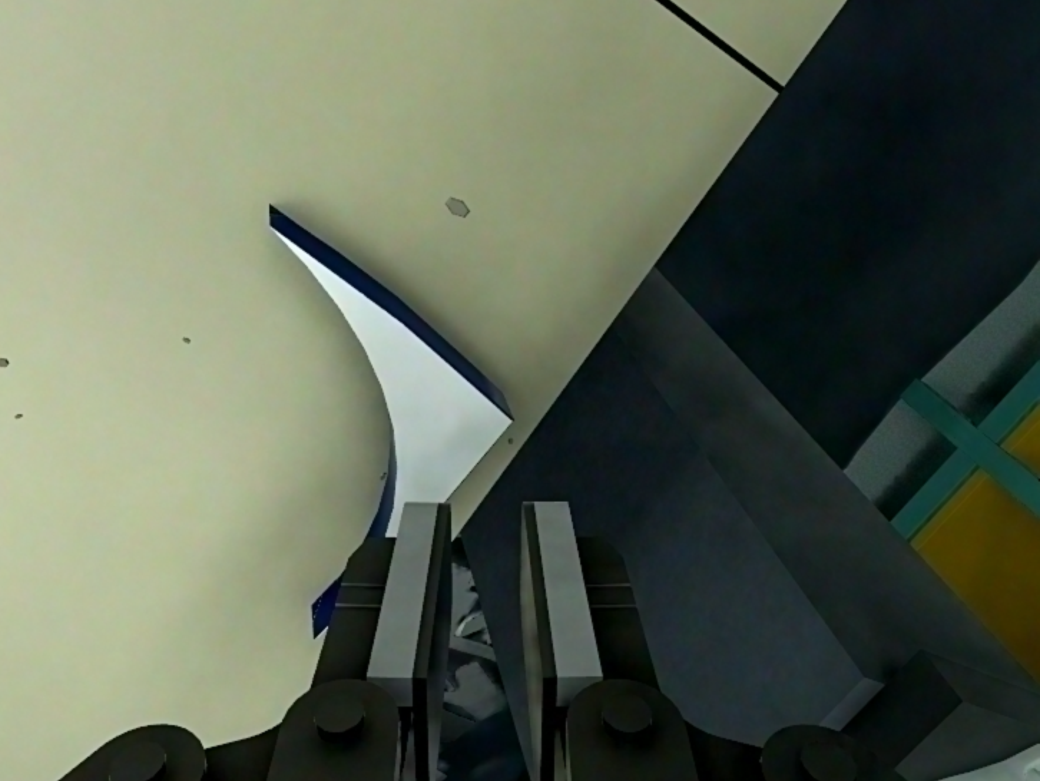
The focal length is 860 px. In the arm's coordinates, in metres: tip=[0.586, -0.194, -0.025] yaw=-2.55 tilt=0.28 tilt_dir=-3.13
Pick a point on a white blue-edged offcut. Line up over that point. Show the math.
White blue-edged offcut: pixel (437, 396)
Going straight down, the gripper lands at: (440, 435)
Error right in the image ≈ 0.000 m
Error up in the image ≈ 0.009 m
Image right, in the arm's axes = (cos(yaw), sin(yaw)) = (cos(-2.55), sin(-2.55)) = (-0.830, -0.558)
Image up, in the arm's axes = (-sin(yaw), cos(yaw)) = (0.558, -0.830)
Move = error right * image right + error up * image up = 0.000 * (-0.830, -0.558) + 0.009 * (0.558, -0.830) = (0.005, -0.007) m
New position = tip + move = (0.586, -0.194) + (0.005, -0.007) = (0.591, -0.201) m
Length of the move = sqrt(0.005^2 + (-0.007)^2) = 0.009 m
Lined up to begin with (within 0.02 m)? 0.009 < 0.02, so yes
